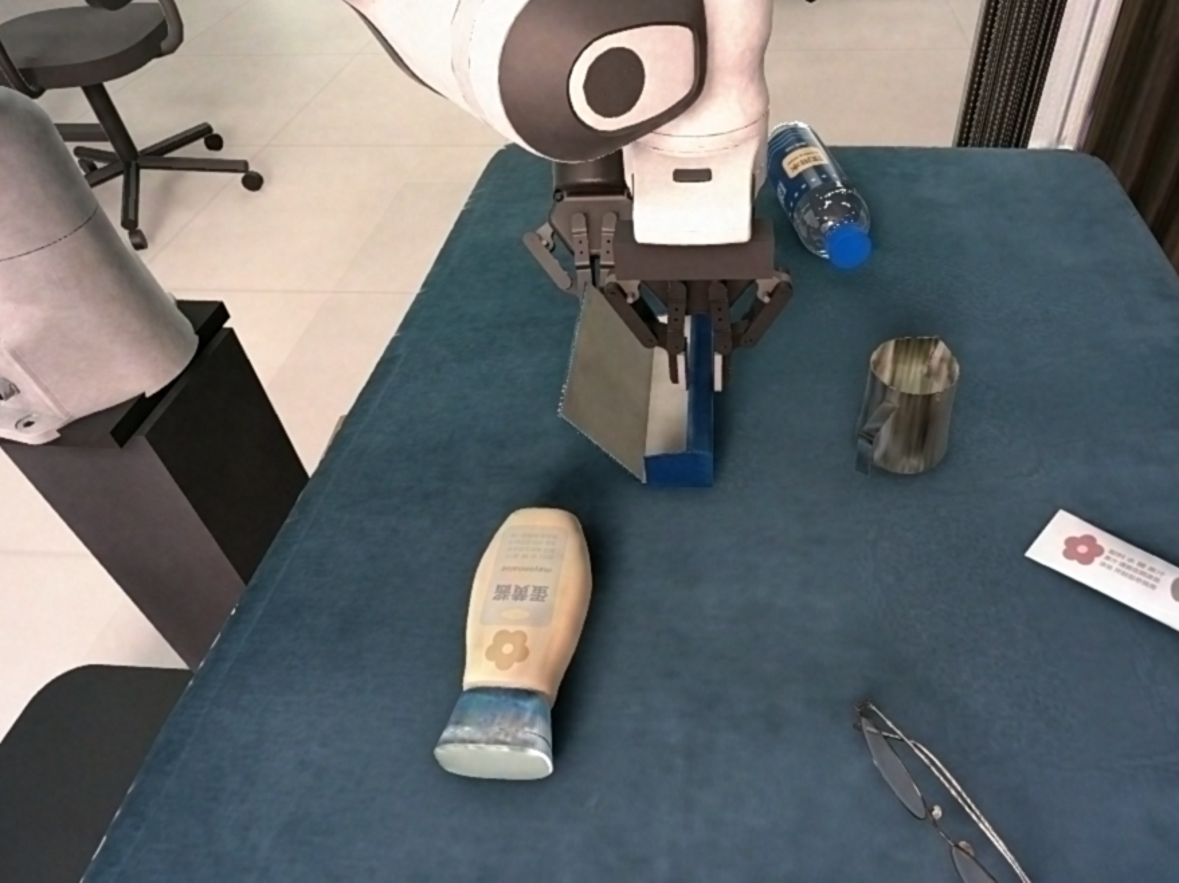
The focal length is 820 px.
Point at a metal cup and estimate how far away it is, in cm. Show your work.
Position in the image: (904, 411)
Edges: (895, 472), (919, 336)
Span in pixels = √((919 − 895)² + (472 − 336)²) = 138 px
Actual span ≈ 9.9 cm
Depth = focal length × actual span ÷ span in pixels = 820 × 9.9 ÷ 138 = 58.8 cm
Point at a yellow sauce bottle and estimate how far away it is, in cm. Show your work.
Position in the image: (539, 587)
Edges: (471, 591), (586, 615)
Span in pixels = √((586 − 471)² + (615 − 591)²) = 117 px
Actual span ≈ 7.0 cm
Depth = focal length × actual span ÷ span in pixels = 820 × 7.0 ÷ 117 = 49.1 cm
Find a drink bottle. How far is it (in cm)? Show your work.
Position in the image: (810, 211)
Edges: (782, 205), (840, 168)
Span in pixels = √((840 − 782)² + (205 − 168)²) = 69 px
Actual span ≈ 6.6 cm
Depth = focal length × actual span ÷ span in pixels = 820 × 6.6 ÷ 69 = 78.4 cm
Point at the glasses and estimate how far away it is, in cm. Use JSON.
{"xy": [960, 862], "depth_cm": 37.6}
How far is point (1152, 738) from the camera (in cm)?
44.8
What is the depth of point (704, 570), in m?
0.539
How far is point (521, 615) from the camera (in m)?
0.468
